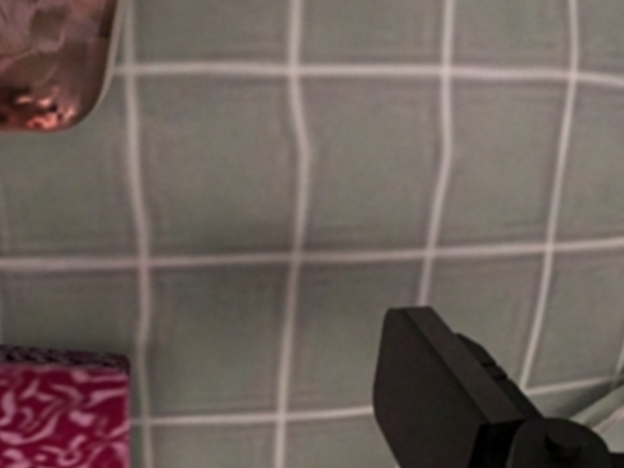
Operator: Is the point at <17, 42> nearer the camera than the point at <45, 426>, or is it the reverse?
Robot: The point at <17, 42>.
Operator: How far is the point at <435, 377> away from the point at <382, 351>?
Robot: About 23 mm.
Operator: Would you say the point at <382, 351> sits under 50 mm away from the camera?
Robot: No.
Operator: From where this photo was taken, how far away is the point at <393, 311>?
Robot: About 111 mm.
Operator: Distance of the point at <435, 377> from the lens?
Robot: About 94 mm.
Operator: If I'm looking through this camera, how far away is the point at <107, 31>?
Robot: About 111 mm.
